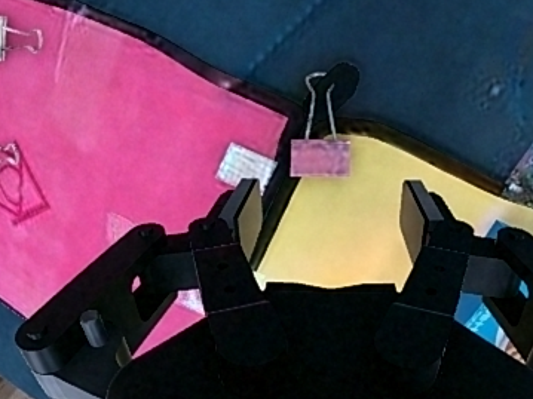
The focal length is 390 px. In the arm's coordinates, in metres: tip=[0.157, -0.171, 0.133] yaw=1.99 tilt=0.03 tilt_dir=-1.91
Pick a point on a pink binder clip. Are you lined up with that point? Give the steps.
Pink binder clip: pixel (325, 165)
Where the gripper would land: (333, 163)
Offset right in the image ~ -0.004 m
Offset up in the image ~ -0.002 m
Image right, in the arm's axes = (cos(yaw), sin(yaw)) = (cos(1.99), sin(1.99)) = (-0.407, 0.913)
Image up, in the arm's axes = (-sin(yaw), cos(yaw)) = (-0.913, -0.407)
Move = offset right * image right + offset up * image up = -0.004 * (-0.407, 0.913) + (-0.002) * (-0.913, -0.407) = (0.003, -0.003) m
Goal = tip + move = (0.157, -0.171) + (0.003, -0.003) = (0.160, -0.174) m
Distance to move = sqrt(0.003**2 + (-0.003)**2) = 0.004 m
Lined up (within 0.02 m)? 0.004 < 0.02, so yes
